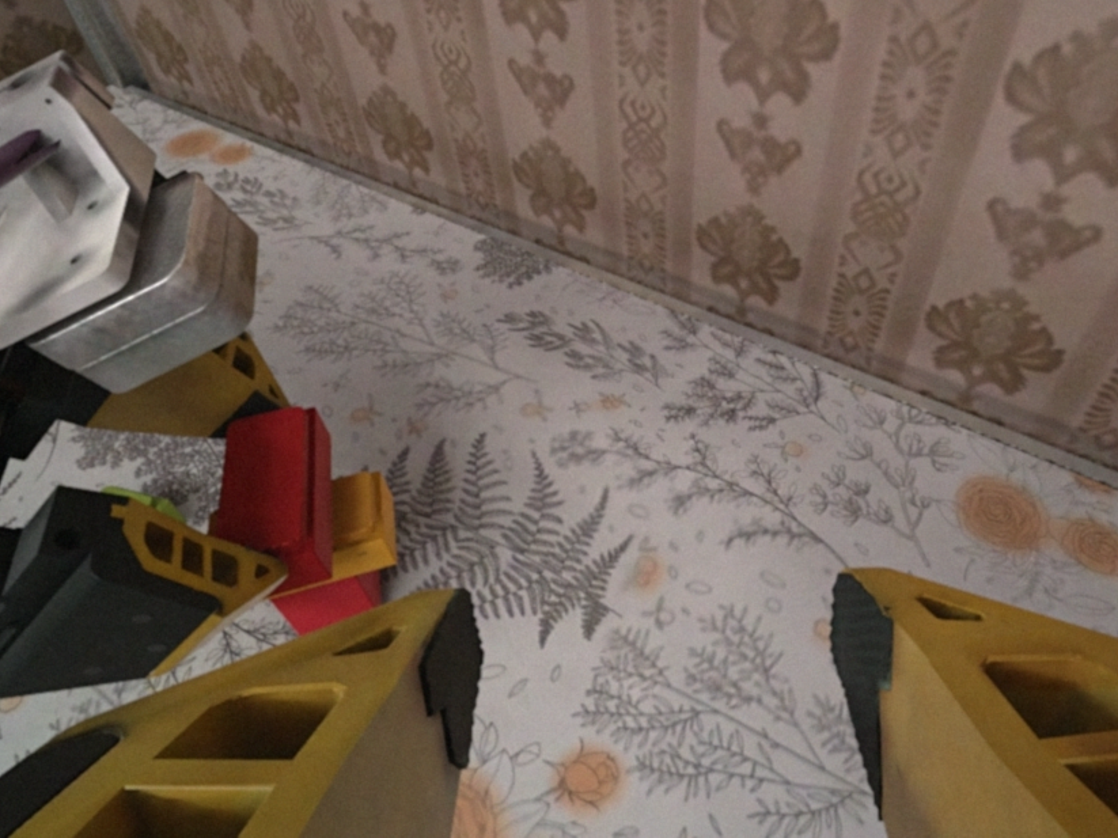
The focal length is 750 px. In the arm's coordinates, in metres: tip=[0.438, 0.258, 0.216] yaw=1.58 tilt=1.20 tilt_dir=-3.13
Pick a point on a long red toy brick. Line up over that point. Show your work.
Long red toy brick: pixel (280, 500)
Spot straight below the gripper: below the picture
Offset right in the picture: about -0.125 m
Offset up in the picture: about 0.103 m
Picture right, in the arm's axes = (cos(yaw), sin(yaw)) = (cos(1.58), sin(1.58)) = (-0.009, 1.000)
Picture up, in the arm's axes = (-sin(yaw), cos(yaw)) = (-1.000, -0.009)
Move = offset right * picture right + offset up * picture up = -0.125 * (-0.009, 1.000) + 0.103 * (-1.000, -0.009) = (-0.102, -0.126) m
New position = tip + move = (0.438, 0.258) + (-0.102, -0.126) = (0.336, 0.132) m
Distance to move = sqrt((-0.102)^2 + (-0.126)^2) = 0.162 m
Lined up already (within 0.02 m)? 0.162 >= 0.02, so no
